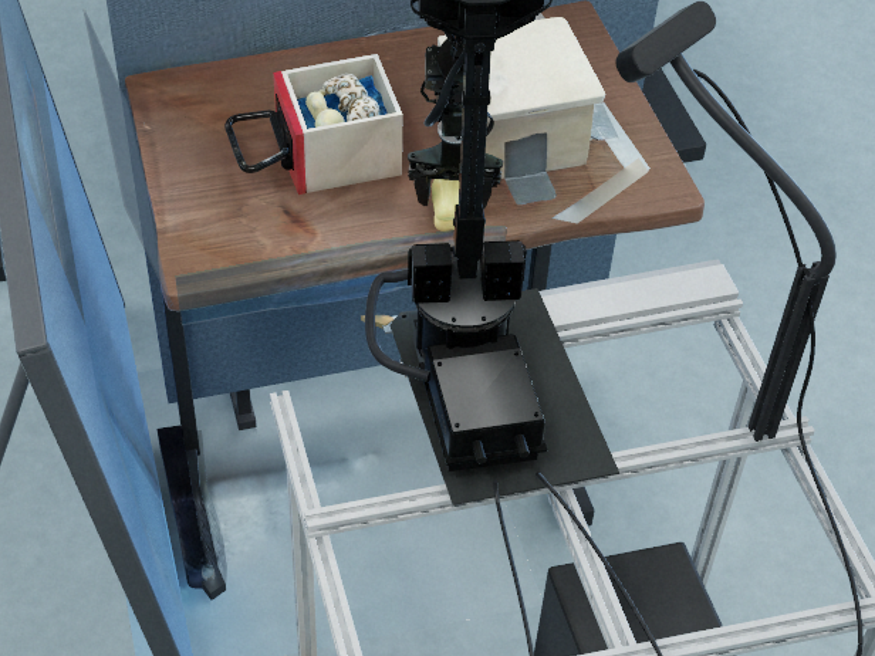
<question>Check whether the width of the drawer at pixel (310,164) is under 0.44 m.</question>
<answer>yes</answer>
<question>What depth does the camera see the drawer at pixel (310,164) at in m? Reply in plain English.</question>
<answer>The camera is 1.68 m from the drawer at pixel (310,164).</answer>
